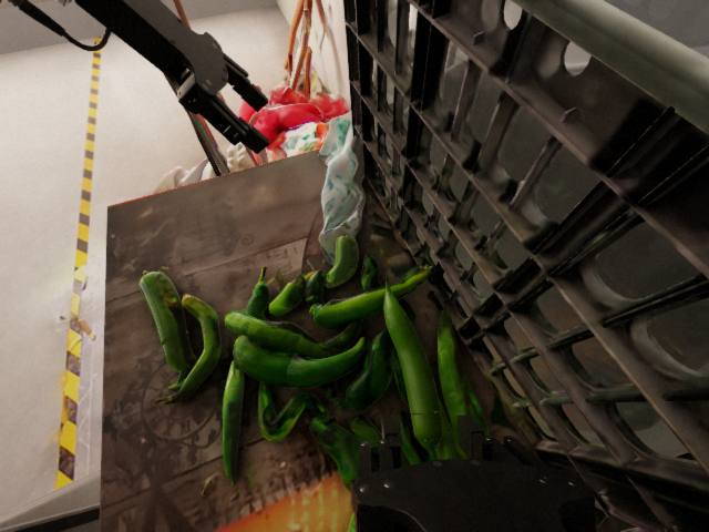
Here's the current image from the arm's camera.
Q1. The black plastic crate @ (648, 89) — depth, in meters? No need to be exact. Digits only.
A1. 0.08

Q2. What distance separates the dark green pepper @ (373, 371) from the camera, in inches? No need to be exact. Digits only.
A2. 11

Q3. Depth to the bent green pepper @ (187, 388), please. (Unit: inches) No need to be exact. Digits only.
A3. 11

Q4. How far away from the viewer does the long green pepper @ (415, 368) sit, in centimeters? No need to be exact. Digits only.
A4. 26

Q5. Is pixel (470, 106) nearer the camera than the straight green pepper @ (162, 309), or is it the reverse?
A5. pixel (470, 106)

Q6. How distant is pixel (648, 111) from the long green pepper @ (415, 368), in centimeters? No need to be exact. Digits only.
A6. 22

